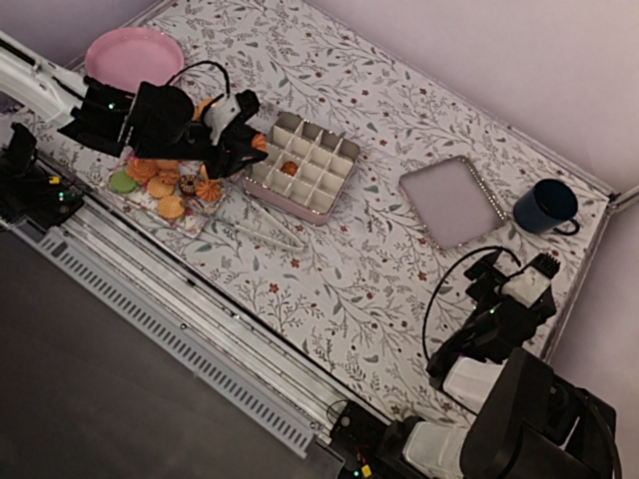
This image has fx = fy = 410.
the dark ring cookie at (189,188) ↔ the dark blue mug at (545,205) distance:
75.6 centimeters.
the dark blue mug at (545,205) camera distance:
90.2 centimeters.
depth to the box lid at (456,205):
88.1 centimeters.
